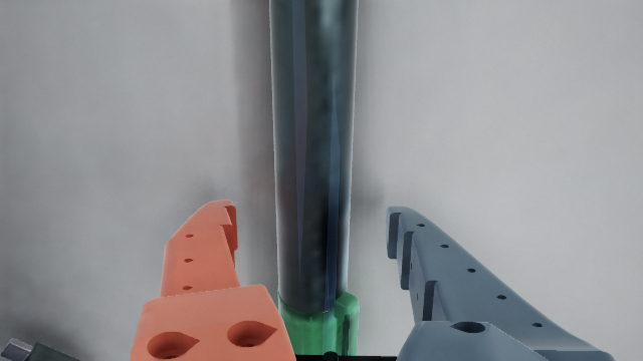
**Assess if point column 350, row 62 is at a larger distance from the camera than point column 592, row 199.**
no

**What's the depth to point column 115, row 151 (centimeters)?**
17.1 cm

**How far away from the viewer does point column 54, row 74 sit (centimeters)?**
15.8 cm

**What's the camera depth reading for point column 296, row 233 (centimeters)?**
16.4 cm

